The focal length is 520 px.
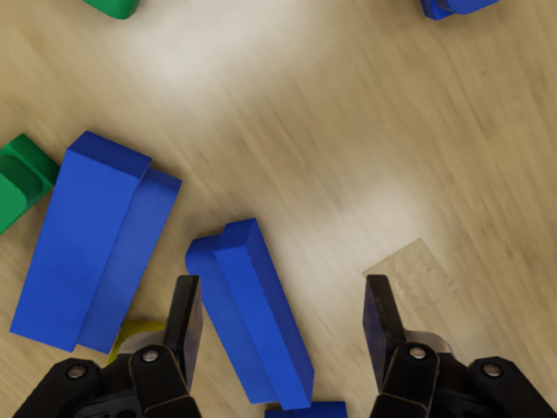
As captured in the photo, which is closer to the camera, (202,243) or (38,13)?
(38,13)

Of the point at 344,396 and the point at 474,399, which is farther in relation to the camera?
the point at 344,396

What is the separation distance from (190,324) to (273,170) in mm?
150

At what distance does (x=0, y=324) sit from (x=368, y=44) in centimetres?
29.2

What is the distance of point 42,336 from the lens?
30.6 cm

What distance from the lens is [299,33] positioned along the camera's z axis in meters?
0.262

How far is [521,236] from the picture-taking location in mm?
316

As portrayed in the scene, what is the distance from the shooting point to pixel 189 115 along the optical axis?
11.03 inches

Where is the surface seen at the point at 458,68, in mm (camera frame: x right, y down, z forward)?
(94, -74, 271)

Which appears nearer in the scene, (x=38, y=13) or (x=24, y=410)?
(x=24, y=410)

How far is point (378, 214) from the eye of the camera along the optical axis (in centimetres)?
30.8

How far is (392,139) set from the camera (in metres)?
0.288

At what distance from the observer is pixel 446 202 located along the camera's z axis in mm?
305

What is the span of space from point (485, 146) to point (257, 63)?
13.6cm

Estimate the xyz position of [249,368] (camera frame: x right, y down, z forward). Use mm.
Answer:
(-18, 100, 324)

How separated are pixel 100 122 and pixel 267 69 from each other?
0.315ft

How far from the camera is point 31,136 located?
0.285m
